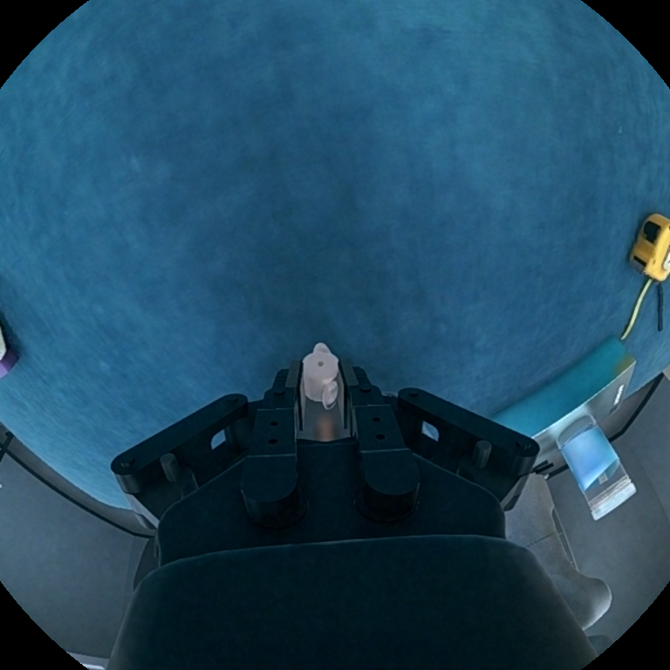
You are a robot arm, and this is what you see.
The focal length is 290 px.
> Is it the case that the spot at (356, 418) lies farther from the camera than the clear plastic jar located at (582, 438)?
No.
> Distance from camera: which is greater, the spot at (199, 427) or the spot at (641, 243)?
Out of the spot at (199, 427) and the spot at (641, 243), the one further from the camera is the spot at (641, 243).
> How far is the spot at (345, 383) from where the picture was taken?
The distance between the lens and the spot at (345, 383) is 12.1 centimeters.
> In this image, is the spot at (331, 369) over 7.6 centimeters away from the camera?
Yes.
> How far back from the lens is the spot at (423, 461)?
Looking through the camera, the spot at (423, 461) is about 7.1 centimeters away.
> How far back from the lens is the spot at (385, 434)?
As far as I can tell, the spot at (385, 434) is 7.4 centimeters from the camera.
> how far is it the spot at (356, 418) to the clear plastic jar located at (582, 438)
Between the spot at (356, 418) and the clear plastic jar located at (582, 438), the distance is 29.8 centimeters.
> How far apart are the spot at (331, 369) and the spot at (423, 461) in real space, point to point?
The 3D distance between the spot at (331, 369) and the spot at (423, 461) comes to 7.8 centimeters.
